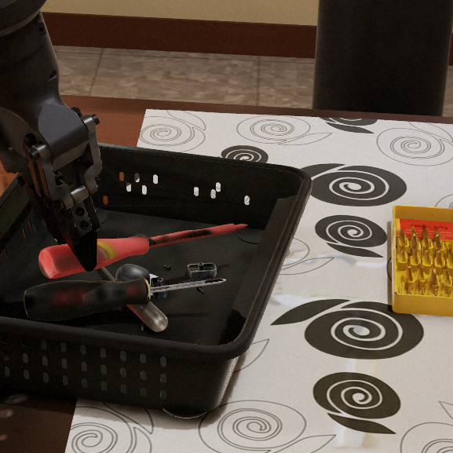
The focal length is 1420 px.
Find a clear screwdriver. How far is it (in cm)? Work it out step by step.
Location: (155, 320)
Opposite edges: (142, 320), (156, 306)
Span in the image = √((156 − 142)² + (320 − 306)²) = 20 px
True span ≈ 1.3 cm
Depth = focal length × true span ÷ span in the image = 1420 × 1.3 ÷ 20 = 92.3 cm
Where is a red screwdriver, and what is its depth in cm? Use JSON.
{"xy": [124, 247], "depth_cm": 89.1}
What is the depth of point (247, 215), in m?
1.01
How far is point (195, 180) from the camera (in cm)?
100.9
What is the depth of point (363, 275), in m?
0.98
